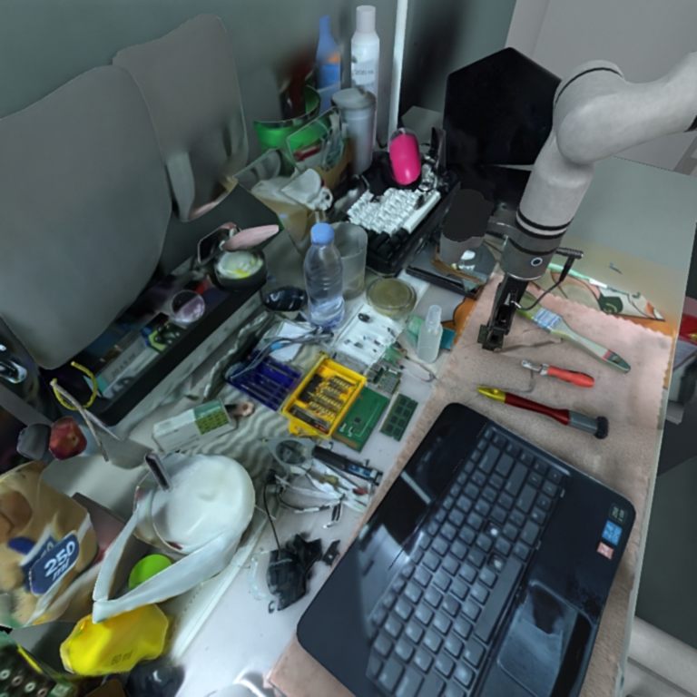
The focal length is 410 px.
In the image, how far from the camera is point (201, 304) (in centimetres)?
53.8

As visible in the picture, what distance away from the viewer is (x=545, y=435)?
1.857ft

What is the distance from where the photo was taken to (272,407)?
589 millimetres

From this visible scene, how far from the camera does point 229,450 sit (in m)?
0.55

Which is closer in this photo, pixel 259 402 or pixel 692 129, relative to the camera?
pixel 692 129

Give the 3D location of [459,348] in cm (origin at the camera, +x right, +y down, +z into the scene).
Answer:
(17.6, 0.1, 65.2)

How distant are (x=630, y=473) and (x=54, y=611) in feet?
2.15

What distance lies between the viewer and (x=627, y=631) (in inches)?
17.29

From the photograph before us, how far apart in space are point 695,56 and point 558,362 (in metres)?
0.41

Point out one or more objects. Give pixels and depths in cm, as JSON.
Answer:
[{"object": "yellow bit case", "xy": [319, 417], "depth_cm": 57.9}, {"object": "translucent spray bottle", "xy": [429, 337], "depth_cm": 59.1}, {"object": "white container", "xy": [203, 528], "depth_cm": 38.1}, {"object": "black laptop", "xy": [460, 538], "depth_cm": 46.9}]

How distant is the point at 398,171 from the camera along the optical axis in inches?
29.79

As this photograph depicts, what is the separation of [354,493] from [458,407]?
0.600ft

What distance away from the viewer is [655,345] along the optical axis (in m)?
0.65

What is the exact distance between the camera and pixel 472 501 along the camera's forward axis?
0.49 metres

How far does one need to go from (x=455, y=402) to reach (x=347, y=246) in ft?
1.09

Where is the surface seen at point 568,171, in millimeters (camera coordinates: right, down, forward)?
(213, -171, 398)

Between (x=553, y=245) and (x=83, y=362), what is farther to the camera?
(x=83, y=362)

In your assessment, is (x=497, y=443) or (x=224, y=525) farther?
(x=497, y=443)
